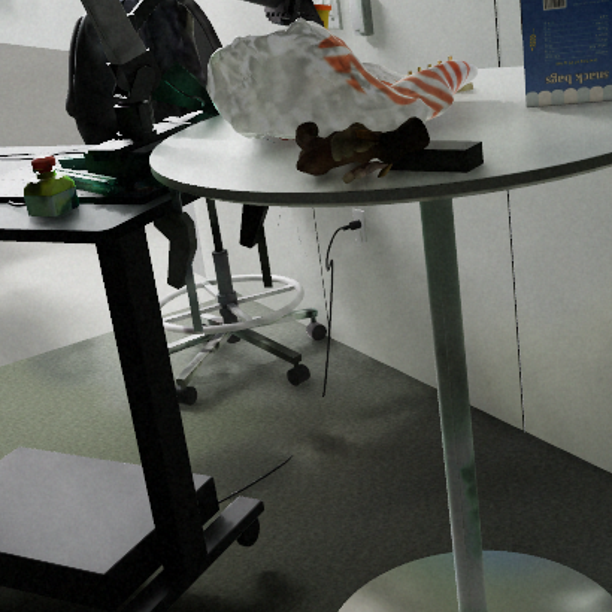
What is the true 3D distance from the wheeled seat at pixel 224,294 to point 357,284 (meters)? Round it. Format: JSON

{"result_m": 0.4}

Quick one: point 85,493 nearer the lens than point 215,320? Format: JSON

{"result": true}

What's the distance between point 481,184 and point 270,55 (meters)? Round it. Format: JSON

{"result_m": 0.5}

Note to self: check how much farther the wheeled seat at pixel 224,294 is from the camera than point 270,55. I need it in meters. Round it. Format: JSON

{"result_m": 1.9}

